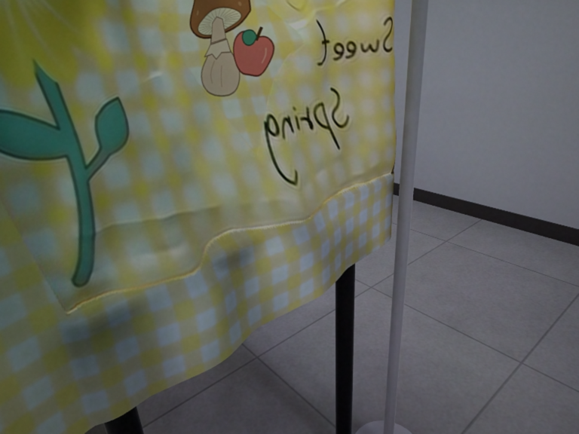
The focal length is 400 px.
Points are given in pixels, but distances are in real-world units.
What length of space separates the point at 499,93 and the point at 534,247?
786mm

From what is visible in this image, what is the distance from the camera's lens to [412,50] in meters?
0.619

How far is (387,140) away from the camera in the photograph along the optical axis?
65.1 centimetres

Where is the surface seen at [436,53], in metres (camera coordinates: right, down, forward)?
(0.811, -0.906, 2.192)

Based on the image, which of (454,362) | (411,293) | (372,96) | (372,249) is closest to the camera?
(372,96)

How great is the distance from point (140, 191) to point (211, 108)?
13.1 cm

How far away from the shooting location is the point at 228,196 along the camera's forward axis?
46.9cm

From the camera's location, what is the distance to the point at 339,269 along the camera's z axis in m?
0.620

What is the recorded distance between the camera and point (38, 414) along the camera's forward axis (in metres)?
0.347

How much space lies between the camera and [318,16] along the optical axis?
527 millimetres

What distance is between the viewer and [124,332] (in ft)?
1.271

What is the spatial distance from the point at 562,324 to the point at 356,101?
1.318m

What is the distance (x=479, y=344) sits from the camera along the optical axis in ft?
4.400

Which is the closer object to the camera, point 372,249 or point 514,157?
point 372,249

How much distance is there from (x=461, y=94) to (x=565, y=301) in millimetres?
1180

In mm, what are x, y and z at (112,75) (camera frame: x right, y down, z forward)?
(-164, -131, 367)

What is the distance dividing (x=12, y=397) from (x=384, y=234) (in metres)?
0.566

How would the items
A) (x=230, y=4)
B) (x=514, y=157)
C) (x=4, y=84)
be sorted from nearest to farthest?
1. (x=4, y=84)
2. (x=230, y=4)
3. (x=514, y=157)

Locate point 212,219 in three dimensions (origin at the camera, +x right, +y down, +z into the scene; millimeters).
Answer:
(-88, 3, 456)

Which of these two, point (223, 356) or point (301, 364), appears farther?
point (301, 364)

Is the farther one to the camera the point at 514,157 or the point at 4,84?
the point at 514,157

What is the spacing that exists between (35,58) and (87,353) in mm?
258

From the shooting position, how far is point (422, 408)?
1.122 m
